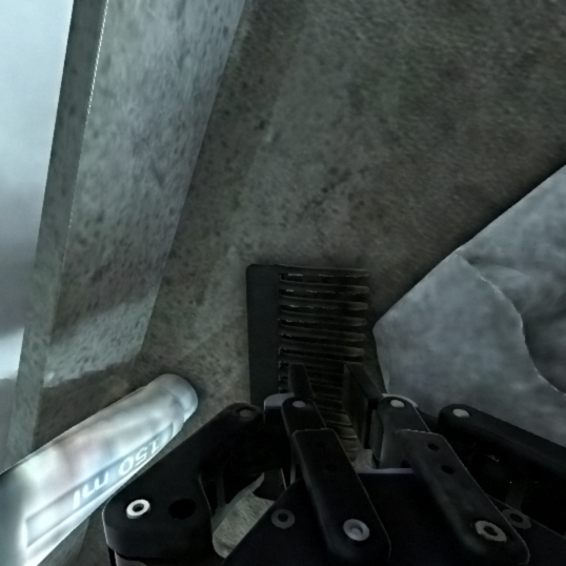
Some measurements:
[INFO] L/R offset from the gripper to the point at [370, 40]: right: 1.5 centimeters
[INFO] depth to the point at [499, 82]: 13.7 centimeters
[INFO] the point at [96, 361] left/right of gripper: left
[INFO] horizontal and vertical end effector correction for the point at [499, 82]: right: 6.1 centimeters, up: 12.4 centimeters
